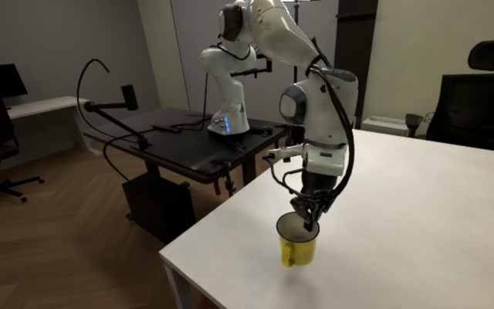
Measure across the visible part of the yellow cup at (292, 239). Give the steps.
Physical size ≈ 8.9 cm
Edges: (278, 241), (317, 236)
Apparent size = √((317 - 278)² + (241 - 236)²) = 39 px
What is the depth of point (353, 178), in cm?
93.7
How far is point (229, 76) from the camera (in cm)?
105.9
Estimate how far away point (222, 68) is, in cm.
102.9
